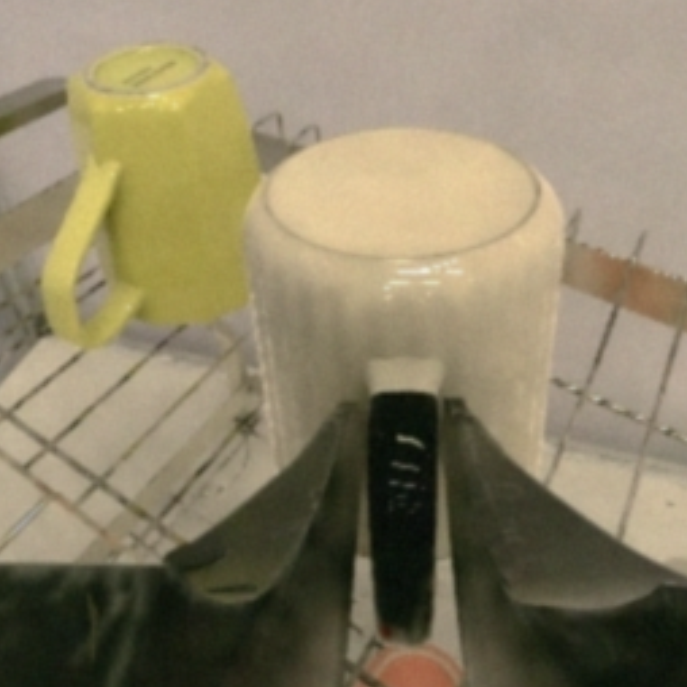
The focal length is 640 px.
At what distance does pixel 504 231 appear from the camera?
0.144 m

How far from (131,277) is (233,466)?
15.65 inches

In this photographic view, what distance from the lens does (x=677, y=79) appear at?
1.308 ft

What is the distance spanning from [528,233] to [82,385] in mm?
671

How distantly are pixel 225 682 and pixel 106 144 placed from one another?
232mm

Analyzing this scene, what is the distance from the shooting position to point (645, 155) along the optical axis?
0.447 metres

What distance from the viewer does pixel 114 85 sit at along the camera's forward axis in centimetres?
24.4

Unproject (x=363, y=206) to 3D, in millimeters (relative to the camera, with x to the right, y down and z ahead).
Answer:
(5, -36, 157)

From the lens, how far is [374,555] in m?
0.141

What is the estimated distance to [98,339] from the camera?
11.07 inches

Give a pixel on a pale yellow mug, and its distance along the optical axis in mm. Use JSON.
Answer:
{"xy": [182, 220], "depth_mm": 267}

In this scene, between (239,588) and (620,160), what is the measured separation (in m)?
0.476

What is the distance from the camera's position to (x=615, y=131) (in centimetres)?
43.9

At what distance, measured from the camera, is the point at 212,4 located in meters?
0.457

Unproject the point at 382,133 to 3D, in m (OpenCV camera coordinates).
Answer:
(0.012, -0.066, 0.188)
